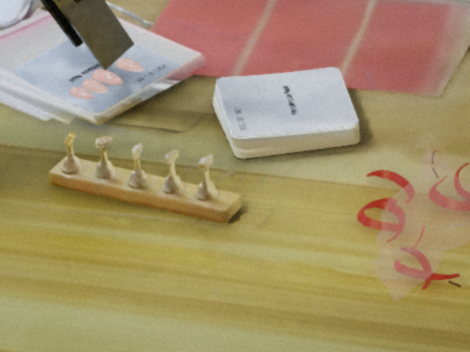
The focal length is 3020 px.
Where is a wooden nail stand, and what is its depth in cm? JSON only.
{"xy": [194, 207], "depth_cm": 167.9}
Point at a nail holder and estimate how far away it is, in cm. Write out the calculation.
Location: (70, 161)
Opposite edges: (71, 132), (71, 175)
Apparent size = 175 - 132 = 43 px
Real size: about 2.5 cm
Depth = focal length * real size / apparent size = 3020 * 2.5 / 43 = 175.6 cm
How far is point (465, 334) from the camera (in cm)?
156.5
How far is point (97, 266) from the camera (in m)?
1.644
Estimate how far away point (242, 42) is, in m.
1.866
